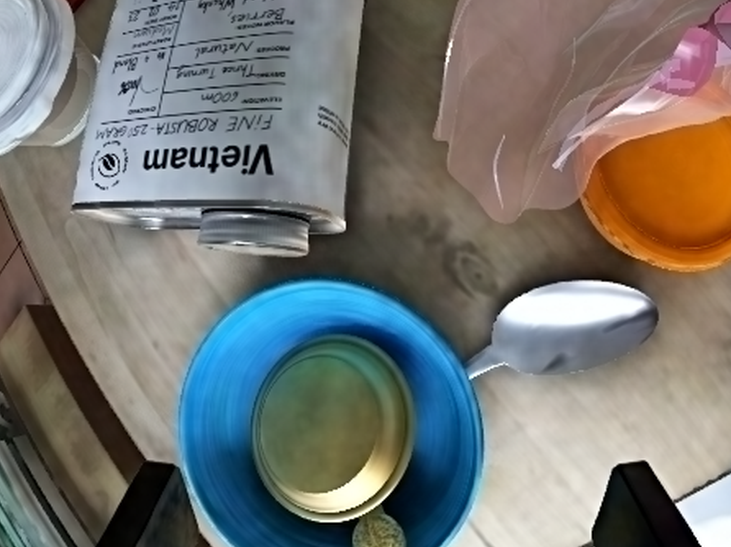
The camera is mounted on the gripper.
**How far is point (389, 87) from where the picture was taken in cm? Digits only.**
21.5

**Which sits further from the lens, point (408, 58) or the coffee tin at (230, 64)?**
point (408, 58)

**Say the depth of the spoon at (569, 328). Report lengths in cm. Digits only.**
18.7

**Give an estimate of the distance between the coffee tin at (230, 64) and point (721, 330). Report lengths in cm. Digits only.**
22.4

**At what distance from the camera does point (721, 330) appear in cm? Digits only.**
17.6

**Find the depth of point (644, 382). Report lengths in cm. Digits only.**
18.3

**Could you tell me how far apart point (305, 501) and point (243, 102) really are in cm? Digits only.**
14.7

**Distance, the spoon at (569, 328) to point (408, 58) in cm? Digits only.**
13.7

